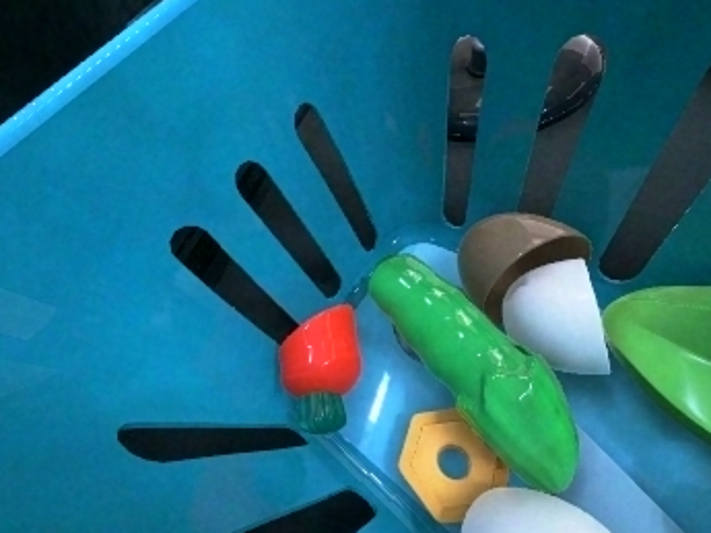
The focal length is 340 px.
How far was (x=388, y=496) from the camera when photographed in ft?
0.399

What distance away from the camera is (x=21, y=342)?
65mm

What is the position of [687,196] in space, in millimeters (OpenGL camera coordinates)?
(138, 30, -164)

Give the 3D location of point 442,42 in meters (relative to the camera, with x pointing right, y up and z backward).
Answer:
(0.028, 0.077, -0.120)

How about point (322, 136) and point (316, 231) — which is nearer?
point (316, 231)

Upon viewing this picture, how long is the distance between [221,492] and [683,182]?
0.707 ft

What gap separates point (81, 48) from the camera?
0.315 metres

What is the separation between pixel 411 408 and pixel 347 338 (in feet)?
0.126

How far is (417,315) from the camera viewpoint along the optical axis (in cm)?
11.9

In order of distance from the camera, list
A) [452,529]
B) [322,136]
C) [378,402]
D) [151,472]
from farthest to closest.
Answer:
[322,136], [378,402], [452,529], [151,472]

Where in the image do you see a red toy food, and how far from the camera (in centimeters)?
(330, 344), 12.5 centimeters

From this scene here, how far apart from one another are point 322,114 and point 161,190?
0.220 feet

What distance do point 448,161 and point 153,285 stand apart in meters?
0.176

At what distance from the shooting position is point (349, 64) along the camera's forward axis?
0.415ft

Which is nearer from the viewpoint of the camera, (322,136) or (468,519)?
(468,519)

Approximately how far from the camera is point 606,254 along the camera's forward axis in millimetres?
158

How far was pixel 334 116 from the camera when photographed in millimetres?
133

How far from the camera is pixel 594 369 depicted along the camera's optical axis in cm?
11.3
